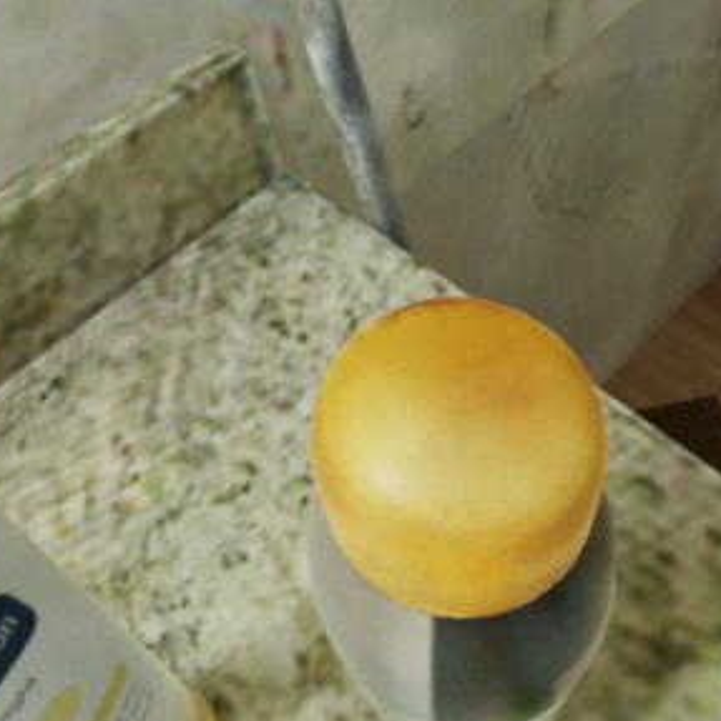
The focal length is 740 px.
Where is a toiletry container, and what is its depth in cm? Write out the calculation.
Location: (481, 712)
Endpoints: (326, 632), (602, 634)
Size in the image = √((602 - 326)² + (634 - 632)²) = 276 px
True size ≈ 4.1 cm
Depth = focal length · true size / size in the image = 740 · 4.1 / 276 = 11.0 cm
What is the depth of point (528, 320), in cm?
9.0
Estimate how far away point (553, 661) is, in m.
0.10
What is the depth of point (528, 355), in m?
0.09
